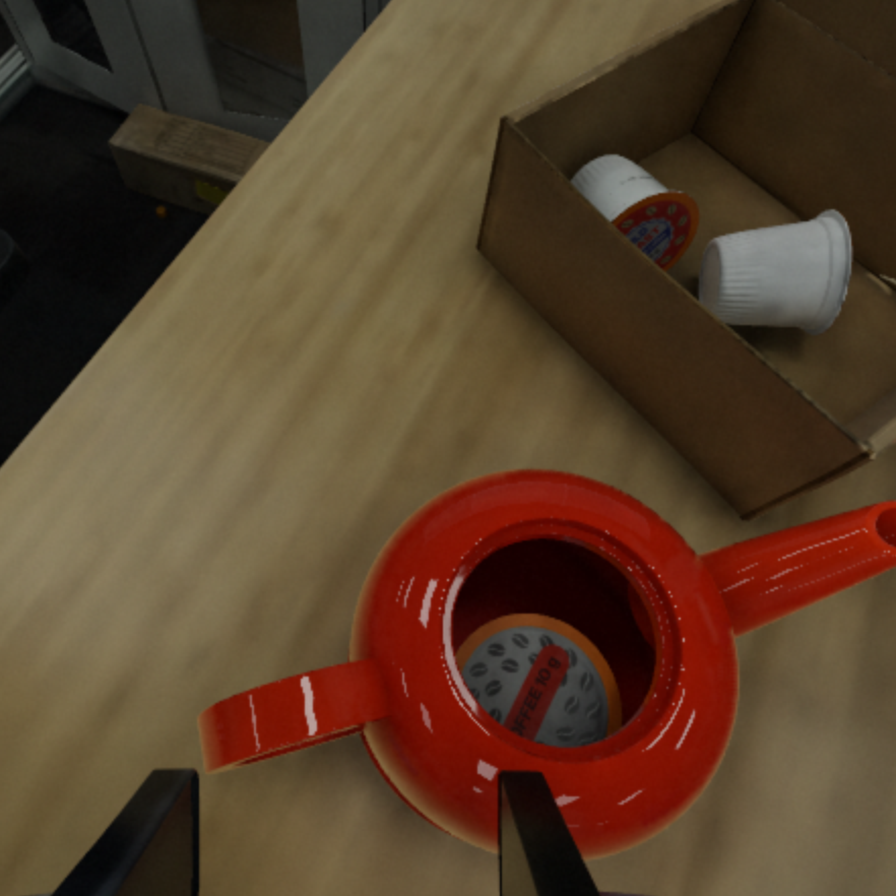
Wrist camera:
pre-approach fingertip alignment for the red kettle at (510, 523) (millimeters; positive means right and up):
37, 46
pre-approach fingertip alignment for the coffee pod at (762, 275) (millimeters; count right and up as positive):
156, 138
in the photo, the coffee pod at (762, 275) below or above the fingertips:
above
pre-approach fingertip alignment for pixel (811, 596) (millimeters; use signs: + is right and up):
115, 27
